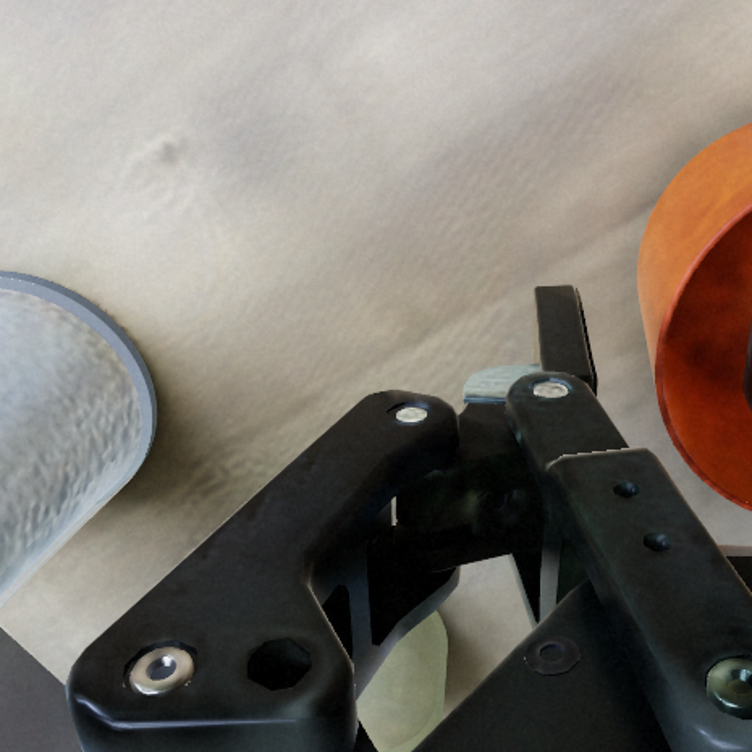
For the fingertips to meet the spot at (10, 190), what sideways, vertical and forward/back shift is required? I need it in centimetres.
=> 13.3cm left, then 1.4cm up, then 4.6cm forward
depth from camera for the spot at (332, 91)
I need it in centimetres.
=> 19.7cm
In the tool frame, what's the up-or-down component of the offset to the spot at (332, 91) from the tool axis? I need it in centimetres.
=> 3.5cm up
